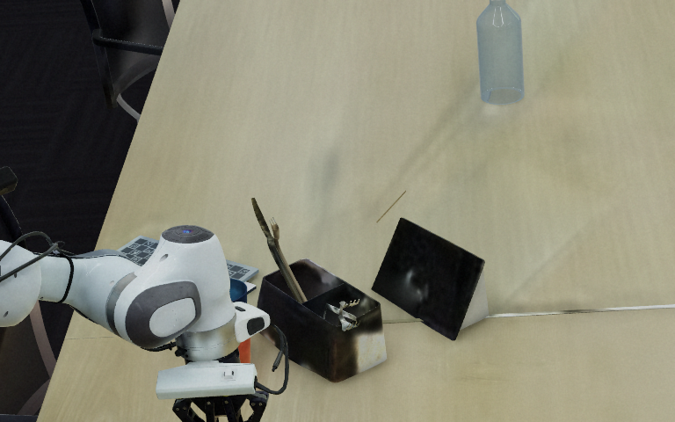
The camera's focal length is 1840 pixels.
> Looking at this photo, would you say the translucent bottle at x=497, y=59 is nearer to the camera than the black tablet at x=431, y=280?
No.
> Between the surface at x=115, y=279 and the long dark utensil at x=285, y=272, what's closest to the camera?
The surface at x=115, y=279.
> how far behind the surface at x=74, y=301, depth-wise, is the brown fork at x=277, y=231 (meters)? A rough figure will do.
0.8 metres.
> Tell me the distance from the viewpoint to the surface at x=443, y=236. Use meters. A rough figure will do.
3.5 metres.
> From the camera's point of view, is the surface at x=175, y=74 more than 3 metres away?
Yes.
> depth of the surface at x=572, y=284
Use meters. A rough figure will do.
3.3 metres.
> Guess how far the surface at x=539, y=351 is from the lens. Use meters. A rough figure will do.
3.1 metres.
